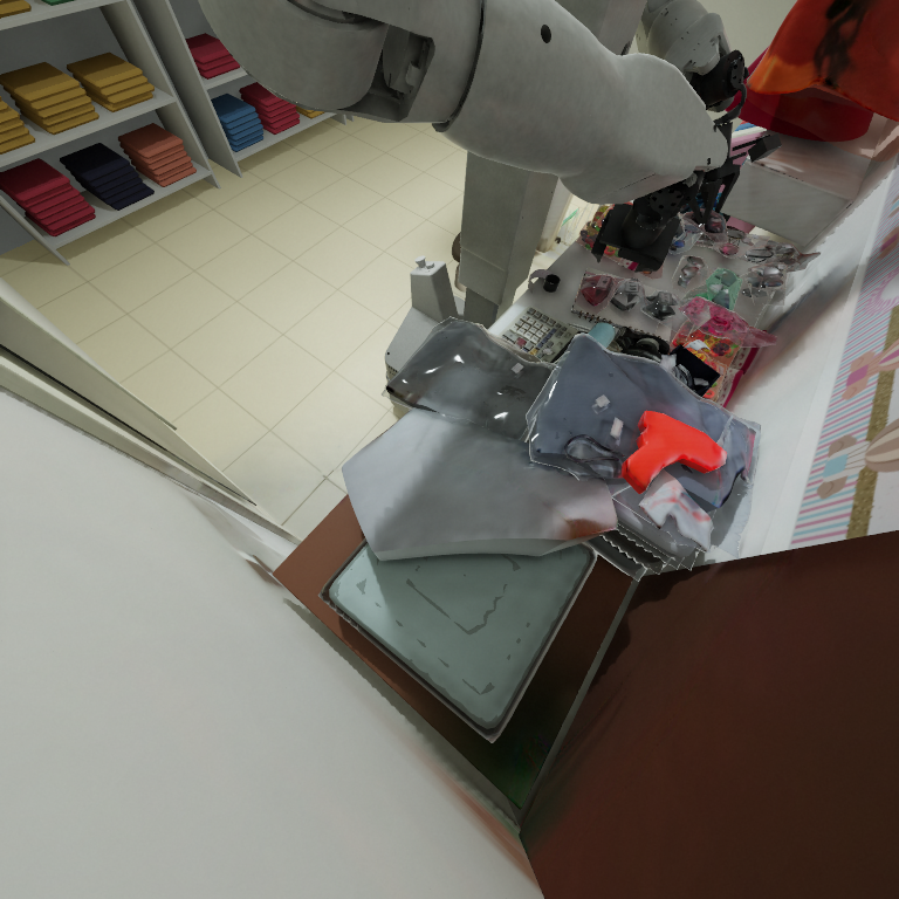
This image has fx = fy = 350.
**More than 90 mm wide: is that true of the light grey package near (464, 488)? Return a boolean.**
true

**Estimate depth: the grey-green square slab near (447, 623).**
about 429 mm

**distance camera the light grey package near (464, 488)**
about 424 mm

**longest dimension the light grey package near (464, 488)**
about 325 mm

